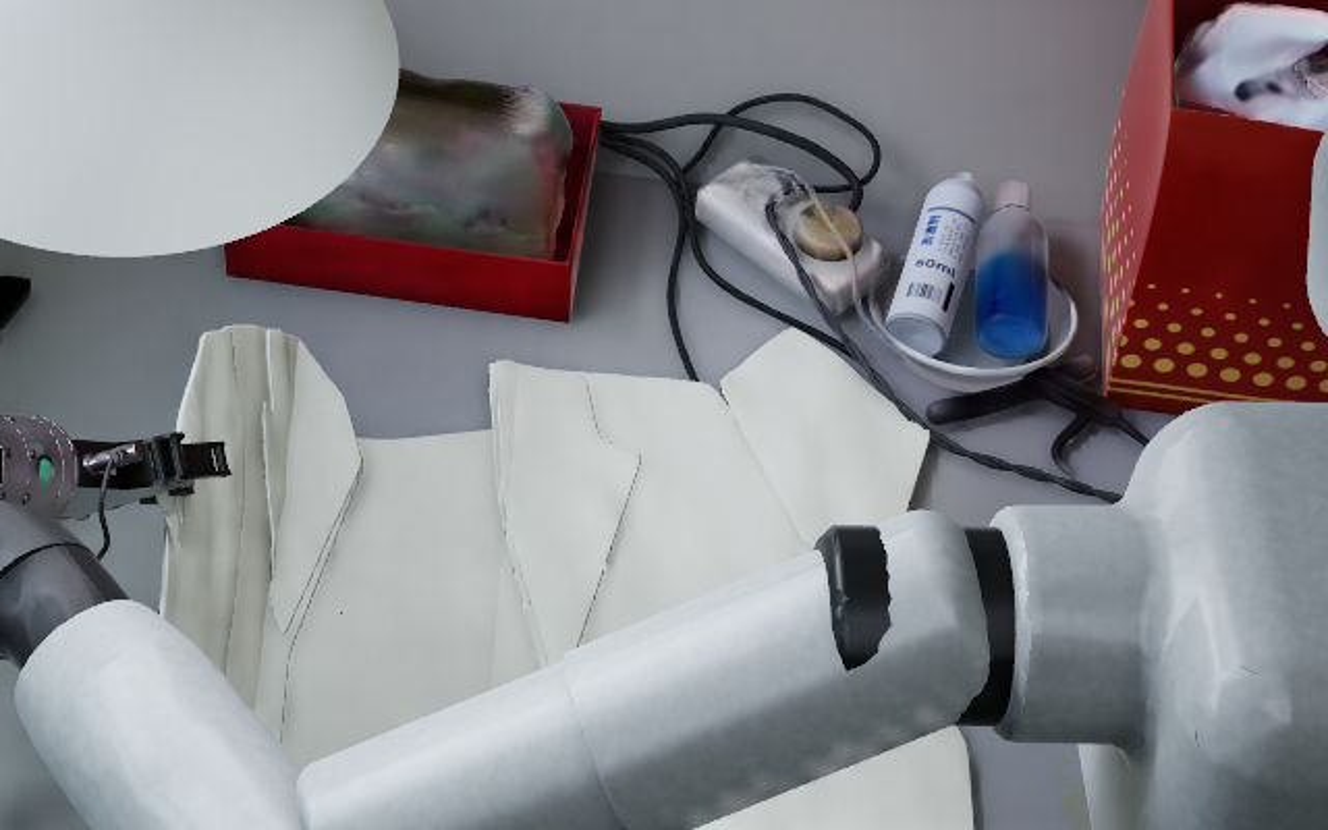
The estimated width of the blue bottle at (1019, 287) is 4 cm.
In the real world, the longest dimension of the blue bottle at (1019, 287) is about 10 cm.
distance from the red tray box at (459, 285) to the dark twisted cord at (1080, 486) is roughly 39 cm
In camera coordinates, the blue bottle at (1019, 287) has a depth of 256 cm.
